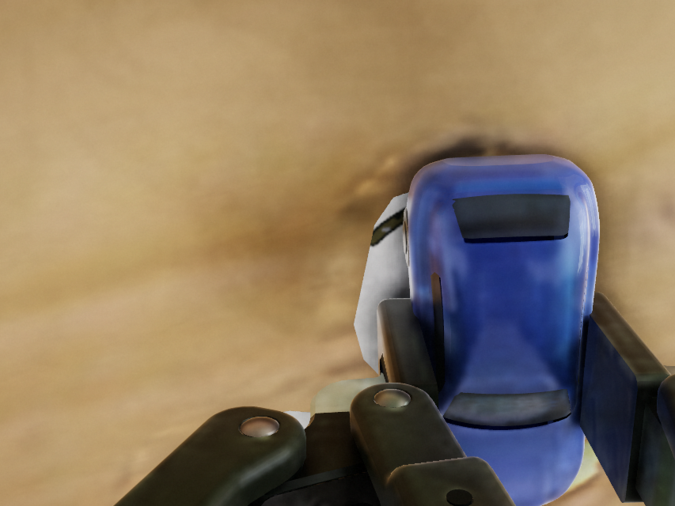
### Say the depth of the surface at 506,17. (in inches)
Roughly 6.0 inches.

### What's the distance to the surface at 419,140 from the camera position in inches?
Roughly 6.2 inches.

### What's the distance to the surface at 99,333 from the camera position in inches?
Roughly 6.7 inches.

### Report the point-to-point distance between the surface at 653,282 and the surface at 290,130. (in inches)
Roughly 2.9 inches.

